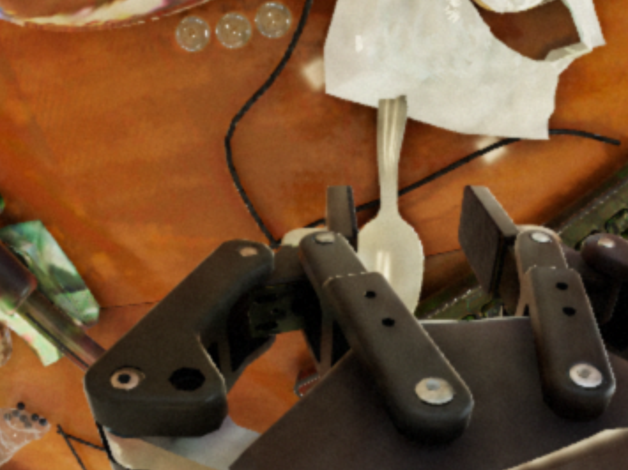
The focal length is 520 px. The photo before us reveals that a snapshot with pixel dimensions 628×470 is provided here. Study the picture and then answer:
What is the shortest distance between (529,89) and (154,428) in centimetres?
20.7

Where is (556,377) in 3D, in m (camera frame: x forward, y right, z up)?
(0.075, 0.038, -0.024)

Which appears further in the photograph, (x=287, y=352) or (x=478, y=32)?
(x=287, y=352)

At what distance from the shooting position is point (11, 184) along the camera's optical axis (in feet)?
0.864

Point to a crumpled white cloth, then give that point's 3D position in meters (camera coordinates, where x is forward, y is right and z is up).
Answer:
[405,0], at (0.199, 0.039, 0.097)

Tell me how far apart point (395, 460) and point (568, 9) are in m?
0.232

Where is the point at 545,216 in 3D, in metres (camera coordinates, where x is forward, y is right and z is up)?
(0.265, 0.127, 0.007)

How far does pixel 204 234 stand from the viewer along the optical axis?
10.73 inches

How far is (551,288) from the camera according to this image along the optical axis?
0.097m

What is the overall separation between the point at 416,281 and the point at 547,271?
0.166 m

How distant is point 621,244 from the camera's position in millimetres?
118

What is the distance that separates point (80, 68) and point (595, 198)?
0.898ft

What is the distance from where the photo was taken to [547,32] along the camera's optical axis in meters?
0.221

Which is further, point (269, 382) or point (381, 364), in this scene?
point (269, 382)

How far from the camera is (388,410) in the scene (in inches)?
2.97

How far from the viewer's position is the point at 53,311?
0.247 meters

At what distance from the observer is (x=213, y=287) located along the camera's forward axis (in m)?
0.105
